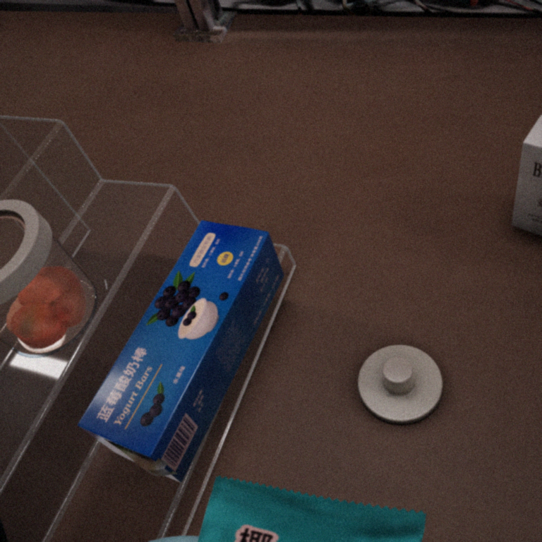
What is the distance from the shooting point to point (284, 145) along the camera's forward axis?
0.598 metres

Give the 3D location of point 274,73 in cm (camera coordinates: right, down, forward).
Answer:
(0.5, -23.7, 67.7)

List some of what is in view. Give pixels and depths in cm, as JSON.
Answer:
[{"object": "small round lid", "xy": [413, 388], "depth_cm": 40.3}, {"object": "blue box", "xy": [222, 315], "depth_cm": 38.4}]

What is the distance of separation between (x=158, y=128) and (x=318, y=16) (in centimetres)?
24.7

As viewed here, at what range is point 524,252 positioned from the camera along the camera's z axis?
45.3 centimetres

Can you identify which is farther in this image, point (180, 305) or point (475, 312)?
point (475, 312)

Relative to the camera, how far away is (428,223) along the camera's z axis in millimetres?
493

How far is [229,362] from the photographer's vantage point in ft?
1.327

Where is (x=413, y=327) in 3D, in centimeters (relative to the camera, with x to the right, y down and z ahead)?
(11.1, 4.4, 43.9)

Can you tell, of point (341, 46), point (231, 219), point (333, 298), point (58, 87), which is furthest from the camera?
point (58, 87)

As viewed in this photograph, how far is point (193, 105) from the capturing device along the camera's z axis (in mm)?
680

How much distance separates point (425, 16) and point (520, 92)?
17.4 cm

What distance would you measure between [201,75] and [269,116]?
13.8cm

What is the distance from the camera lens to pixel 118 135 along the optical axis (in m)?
0.683

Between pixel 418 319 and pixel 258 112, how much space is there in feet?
1.056

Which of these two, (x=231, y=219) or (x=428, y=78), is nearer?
(x=231, y=219)

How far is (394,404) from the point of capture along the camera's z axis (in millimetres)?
400

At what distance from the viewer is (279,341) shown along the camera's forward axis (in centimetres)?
46.2
